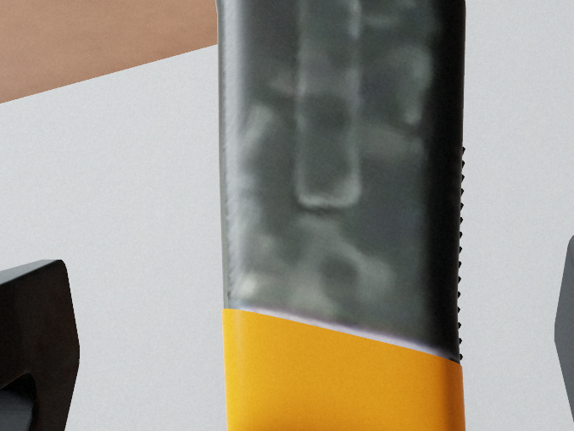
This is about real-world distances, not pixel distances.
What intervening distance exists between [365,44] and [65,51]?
14.3 centimetres

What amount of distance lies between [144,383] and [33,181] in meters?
0.064

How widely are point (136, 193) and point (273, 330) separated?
0.121 m

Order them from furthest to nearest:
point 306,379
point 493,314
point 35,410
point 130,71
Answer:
point 130,71 → point 493,314 → point 306,379 → point 35,410

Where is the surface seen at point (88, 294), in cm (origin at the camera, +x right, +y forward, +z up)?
(-5.2, 21.0, -2.1)

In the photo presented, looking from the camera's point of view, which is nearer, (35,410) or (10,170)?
(35,410)

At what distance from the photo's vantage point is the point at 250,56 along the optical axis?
120 mm

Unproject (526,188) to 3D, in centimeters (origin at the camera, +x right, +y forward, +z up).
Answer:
(6.5, 21.5, 0.7)

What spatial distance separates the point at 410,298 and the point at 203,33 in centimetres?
15.2

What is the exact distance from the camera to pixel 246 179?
4.48 inches

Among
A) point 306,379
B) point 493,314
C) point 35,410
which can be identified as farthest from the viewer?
point 493,314

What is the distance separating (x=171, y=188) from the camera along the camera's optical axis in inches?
8.61

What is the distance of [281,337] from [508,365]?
112 millimetres

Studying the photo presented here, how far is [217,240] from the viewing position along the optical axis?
0.213 metres

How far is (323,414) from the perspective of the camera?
102 millimetres

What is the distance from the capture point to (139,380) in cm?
20.2

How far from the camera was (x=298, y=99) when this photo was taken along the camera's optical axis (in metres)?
0.117

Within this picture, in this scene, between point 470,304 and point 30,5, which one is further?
point 30,5

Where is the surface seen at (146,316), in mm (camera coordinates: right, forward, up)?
(-36, 207, -26)

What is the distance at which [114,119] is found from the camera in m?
0.226

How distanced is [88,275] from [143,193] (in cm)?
2.7

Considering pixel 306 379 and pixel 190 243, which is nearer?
pixel 306 379

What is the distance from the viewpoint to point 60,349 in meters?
0.091
